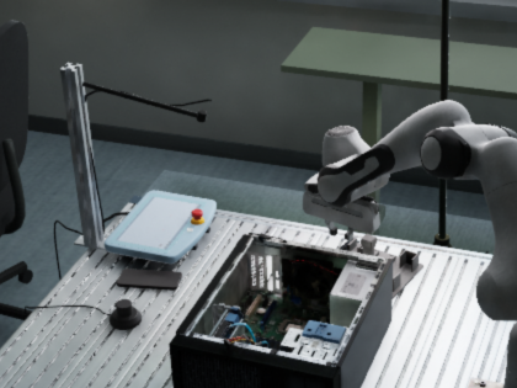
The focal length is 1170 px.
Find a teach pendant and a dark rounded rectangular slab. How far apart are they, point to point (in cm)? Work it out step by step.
Teach pendant: at (155, 239), depth ≈ 298.6 cm
Dark rounded rectangular slab: at (128, 280), depth ≈ 290.1 cm
Difference in the image plane ≈ 11.6 cm
Depth difference = 298.6 − 290.1 = 8.5 cm
Distance = √(difference in the image plane² + depth difference²) = √(11.6² + 8.5²) = 14.4 cm
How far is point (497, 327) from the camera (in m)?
2.696
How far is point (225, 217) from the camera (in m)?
3.147
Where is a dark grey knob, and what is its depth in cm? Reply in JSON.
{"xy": [123, 320], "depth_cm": 273.7}
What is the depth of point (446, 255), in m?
2.935
